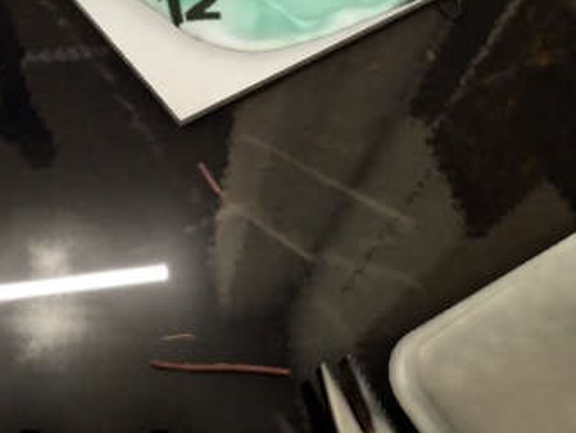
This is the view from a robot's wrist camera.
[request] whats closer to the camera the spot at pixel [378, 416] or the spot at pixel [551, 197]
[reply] spot at pixel [378, 416]
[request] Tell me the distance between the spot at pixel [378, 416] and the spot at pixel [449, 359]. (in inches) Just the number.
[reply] 0.9
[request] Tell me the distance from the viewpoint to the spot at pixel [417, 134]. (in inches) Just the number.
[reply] 8.0
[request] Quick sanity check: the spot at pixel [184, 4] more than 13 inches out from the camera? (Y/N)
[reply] N
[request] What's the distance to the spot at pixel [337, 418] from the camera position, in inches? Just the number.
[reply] 5.1
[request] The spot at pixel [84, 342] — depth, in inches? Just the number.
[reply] 5.4
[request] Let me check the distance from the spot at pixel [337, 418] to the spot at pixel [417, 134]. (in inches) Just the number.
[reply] 4.2
